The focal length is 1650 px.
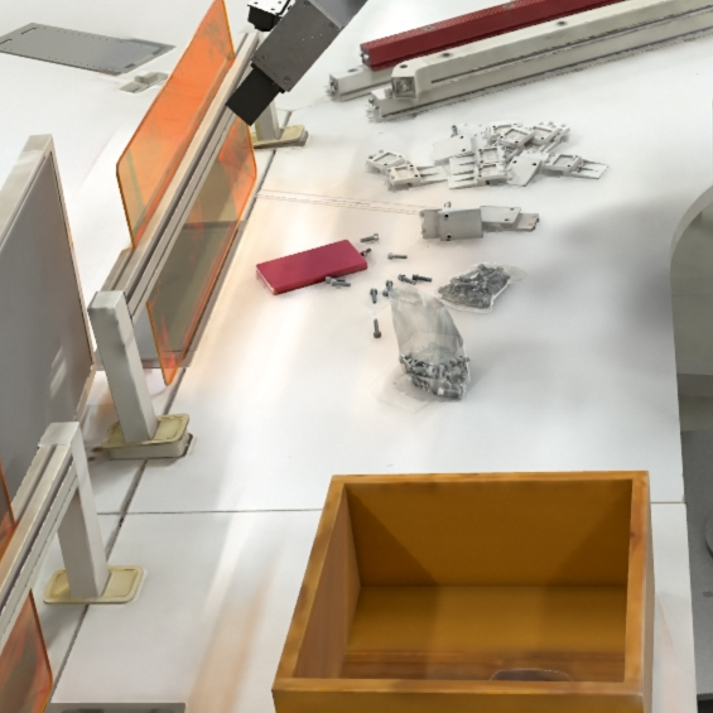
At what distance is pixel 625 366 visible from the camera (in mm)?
1948

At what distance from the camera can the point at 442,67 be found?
265.4 centimetres

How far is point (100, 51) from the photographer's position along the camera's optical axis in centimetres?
312.3

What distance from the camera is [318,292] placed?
2202mm

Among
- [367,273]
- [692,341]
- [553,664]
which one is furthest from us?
[692,341]

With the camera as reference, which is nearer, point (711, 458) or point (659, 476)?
point (659, 476)

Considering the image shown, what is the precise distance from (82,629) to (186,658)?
0.126 meters

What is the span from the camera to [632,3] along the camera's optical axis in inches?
108.64

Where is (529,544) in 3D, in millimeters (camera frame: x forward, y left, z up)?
(1575, -165, -180)

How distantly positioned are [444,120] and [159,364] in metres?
0.780

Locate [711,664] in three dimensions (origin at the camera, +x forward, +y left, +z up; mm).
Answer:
(1937, -417, -362)

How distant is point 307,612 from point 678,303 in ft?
7.327

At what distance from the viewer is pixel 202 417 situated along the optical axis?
197.0 cm

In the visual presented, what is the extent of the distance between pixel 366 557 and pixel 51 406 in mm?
451

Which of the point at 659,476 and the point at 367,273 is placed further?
the point at 367,273

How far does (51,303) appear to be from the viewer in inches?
74.07

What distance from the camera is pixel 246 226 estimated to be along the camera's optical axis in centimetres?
239.7
